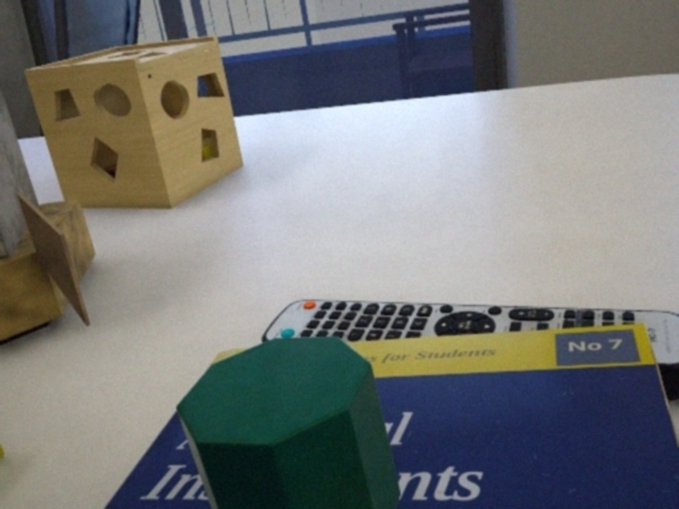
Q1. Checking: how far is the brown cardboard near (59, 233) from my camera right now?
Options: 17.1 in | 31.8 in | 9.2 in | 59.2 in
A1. 17.1 in

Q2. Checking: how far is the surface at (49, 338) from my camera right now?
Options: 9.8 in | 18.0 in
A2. 18.0 in

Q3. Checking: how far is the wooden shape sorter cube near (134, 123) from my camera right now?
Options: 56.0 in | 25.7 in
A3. 25.7 in

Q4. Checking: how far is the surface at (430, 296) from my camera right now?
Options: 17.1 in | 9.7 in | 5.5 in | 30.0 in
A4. 17.1 in

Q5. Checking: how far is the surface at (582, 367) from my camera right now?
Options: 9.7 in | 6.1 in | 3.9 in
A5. 9.7 in

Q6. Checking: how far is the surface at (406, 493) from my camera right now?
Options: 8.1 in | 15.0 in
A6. 8.1 in

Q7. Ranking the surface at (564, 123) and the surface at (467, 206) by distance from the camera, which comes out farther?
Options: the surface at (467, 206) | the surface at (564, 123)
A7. the surface at (564, 123)

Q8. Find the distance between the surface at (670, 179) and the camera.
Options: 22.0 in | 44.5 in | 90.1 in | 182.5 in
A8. 22.0 in

